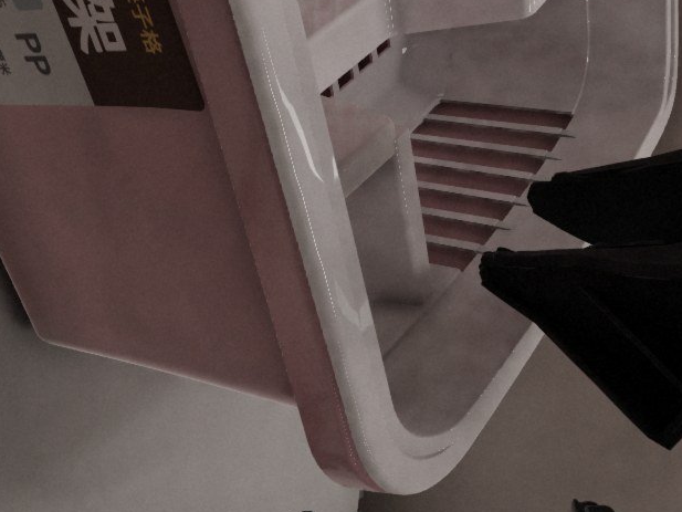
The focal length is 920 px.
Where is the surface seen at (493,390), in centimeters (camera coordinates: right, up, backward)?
(5.2, -4.6, -30.8)

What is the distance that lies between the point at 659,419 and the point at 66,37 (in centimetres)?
19.5

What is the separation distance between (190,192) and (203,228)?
1.1 cm

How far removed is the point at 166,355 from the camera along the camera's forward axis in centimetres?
29.3

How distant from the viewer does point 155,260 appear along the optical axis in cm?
27.0

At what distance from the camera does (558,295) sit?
28.2cm

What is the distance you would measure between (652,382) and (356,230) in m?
0.120

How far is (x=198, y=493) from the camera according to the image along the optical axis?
1.384ft

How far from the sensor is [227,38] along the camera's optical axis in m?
0.188

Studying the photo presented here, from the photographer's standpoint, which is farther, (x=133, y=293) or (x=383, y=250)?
(x=383, y=250)

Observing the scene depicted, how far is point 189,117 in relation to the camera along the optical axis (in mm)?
230

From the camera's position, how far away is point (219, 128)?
0.202 metres

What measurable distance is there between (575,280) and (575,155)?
169mm

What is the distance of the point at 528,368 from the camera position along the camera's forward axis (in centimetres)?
54.6

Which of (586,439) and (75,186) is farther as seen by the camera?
(586,439)

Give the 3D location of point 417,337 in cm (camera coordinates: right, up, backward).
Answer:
(2.8, -3.0, -33.3)

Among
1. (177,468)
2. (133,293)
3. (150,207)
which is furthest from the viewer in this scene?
(177,468)

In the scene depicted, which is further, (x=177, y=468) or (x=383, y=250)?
(x=177, y=468)

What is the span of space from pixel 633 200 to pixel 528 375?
0.257 metres

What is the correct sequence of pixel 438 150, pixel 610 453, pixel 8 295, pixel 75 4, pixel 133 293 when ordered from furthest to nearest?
1. pixel 610 453
2. pixel 438 150
3. pixel 8 295
4. pixel 133 293
5. pixel 75 4

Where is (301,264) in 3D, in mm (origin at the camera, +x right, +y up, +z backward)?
(-9, -2, -213)

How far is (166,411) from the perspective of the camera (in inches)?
15.68

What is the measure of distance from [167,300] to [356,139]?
3.13 inches
